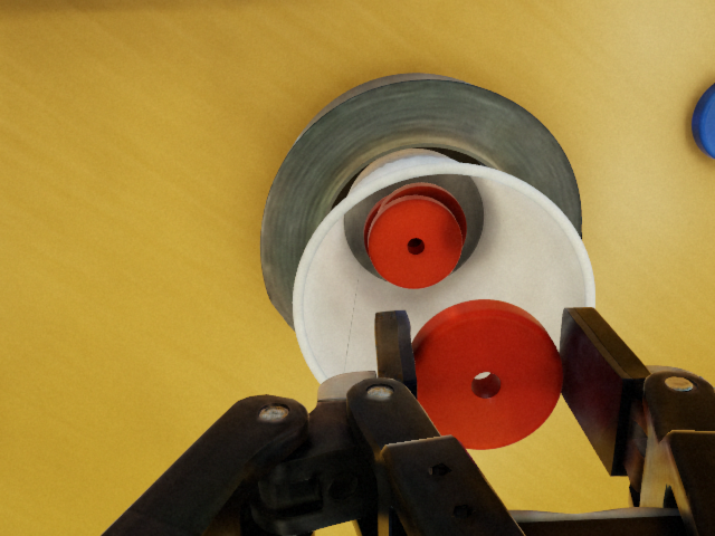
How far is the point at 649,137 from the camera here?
0.985 ft

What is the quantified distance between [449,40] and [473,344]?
0.17 meters

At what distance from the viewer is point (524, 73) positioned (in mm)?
290

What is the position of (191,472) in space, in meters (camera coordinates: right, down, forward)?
(-0.024, 0.030, 0.101)

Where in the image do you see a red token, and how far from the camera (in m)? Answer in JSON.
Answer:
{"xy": [426, 216], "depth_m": 0.269}

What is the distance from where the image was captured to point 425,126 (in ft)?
0.82

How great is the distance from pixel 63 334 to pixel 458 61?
0.711ft

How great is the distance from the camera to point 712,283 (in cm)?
32.3

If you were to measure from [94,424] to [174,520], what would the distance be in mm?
276

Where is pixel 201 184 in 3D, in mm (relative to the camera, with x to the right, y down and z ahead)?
(-68, -36, 304)

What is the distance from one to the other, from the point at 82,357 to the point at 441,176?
188 mm

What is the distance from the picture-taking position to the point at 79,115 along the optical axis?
293 mm

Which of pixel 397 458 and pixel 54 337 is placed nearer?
pixel 397 458

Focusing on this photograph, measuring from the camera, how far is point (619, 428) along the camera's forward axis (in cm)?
13.3

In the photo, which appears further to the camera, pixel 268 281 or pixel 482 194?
pixel 482 194

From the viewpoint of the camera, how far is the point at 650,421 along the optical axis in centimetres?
11.5

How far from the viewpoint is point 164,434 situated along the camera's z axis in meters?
0.34

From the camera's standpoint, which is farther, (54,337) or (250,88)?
(54,337)
